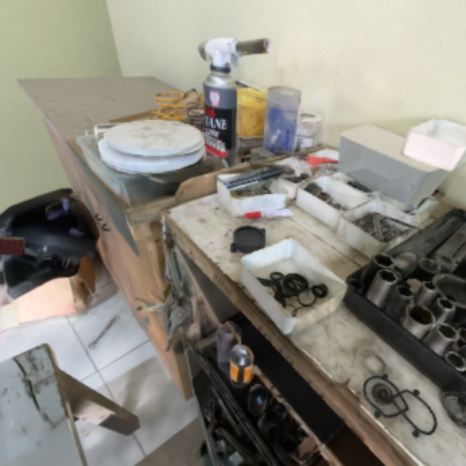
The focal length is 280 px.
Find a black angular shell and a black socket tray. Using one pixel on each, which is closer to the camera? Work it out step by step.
Black angular shell: pixel (58, 244), depth ≈ 96.4 cm
Black socket tray: pixel (445, 372), depth ≈ 28.0 cm
Compare the depths: 28.0 < 96.4
Closer to the camera: black socket tray
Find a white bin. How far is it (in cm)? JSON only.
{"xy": [357, 198], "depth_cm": 53.4}
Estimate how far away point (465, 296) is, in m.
0.349
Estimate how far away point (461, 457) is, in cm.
24.6
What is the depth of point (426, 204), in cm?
55.4
